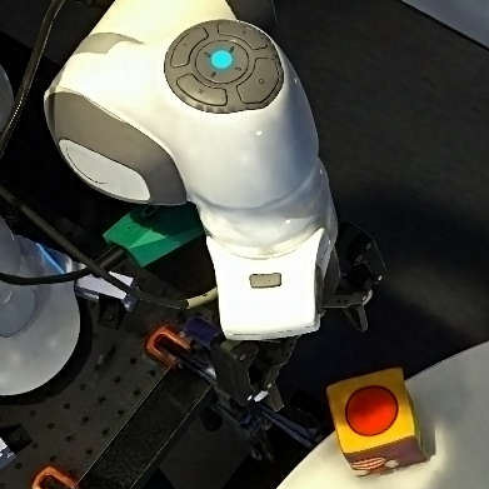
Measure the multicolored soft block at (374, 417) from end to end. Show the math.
Actual size ≈ 10.1 cm
Endpoints: (364, 375), (388, 470)
Size in the image = sqrt((388 - 364)^2 + (470 - 375)^2) = 98 px
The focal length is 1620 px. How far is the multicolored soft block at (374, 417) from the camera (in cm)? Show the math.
Distance = focal length * actual size / size in the image = 1620 * 10.1 / 98 = 167.0 cm
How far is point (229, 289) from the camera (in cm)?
104.9
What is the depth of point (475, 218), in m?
2.59
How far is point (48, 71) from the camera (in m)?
1.84
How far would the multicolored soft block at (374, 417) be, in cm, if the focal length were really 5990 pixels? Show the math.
Distance = focal length * actual size / size in the image = 5990 * 10.1 / 98 = 617.3 cm
